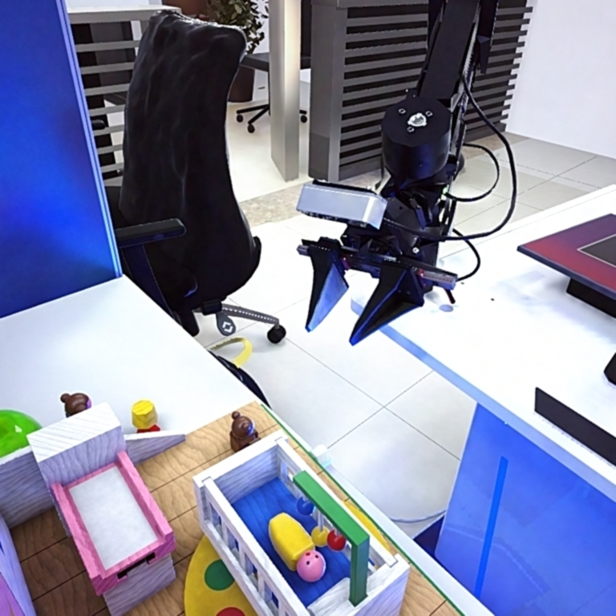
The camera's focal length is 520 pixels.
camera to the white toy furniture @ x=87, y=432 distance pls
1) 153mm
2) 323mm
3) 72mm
2
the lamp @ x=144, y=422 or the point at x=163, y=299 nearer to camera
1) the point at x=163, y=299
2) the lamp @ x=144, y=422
2
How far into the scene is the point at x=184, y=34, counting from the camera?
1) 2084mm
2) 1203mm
2
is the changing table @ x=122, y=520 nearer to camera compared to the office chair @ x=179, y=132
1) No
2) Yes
2
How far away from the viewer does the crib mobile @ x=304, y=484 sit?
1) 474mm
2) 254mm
2
